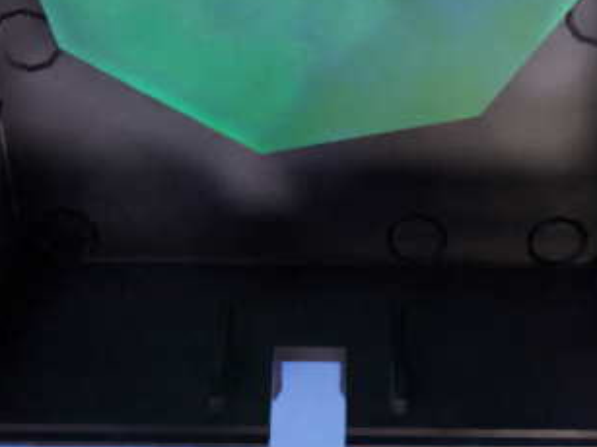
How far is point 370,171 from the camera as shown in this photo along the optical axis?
0.131 meters

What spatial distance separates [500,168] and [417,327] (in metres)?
0.019

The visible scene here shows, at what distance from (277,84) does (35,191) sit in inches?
1.15

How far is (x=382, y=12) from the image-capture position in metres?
0.118

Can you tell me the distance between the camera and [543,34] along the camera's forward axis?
0.388ft

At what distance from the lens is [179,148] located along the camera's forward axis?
5.13 inches

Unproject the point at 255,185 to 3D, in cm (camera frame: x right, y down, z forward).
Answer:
(-0.4, -0.4, 13.3)

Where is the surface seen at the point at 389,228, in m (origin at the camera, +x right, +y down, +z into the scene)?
(0.010, 0.001, 0.135)

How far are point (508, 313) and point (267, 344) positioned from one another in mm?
25

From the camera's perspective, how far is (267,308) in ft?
0.440

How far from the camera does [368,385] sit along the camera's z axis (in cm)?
12.6

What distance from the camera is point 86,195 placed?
13.4cm

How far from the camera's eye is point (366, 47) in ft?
0.393

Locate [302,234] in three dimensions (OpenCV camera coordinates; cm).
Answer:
(0.0, 0.1, 13.6)

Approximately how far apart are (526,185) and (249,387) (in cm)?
3.5

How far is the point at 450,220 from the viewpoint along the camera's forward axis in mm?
134

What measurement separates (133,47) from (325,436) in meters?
0.060
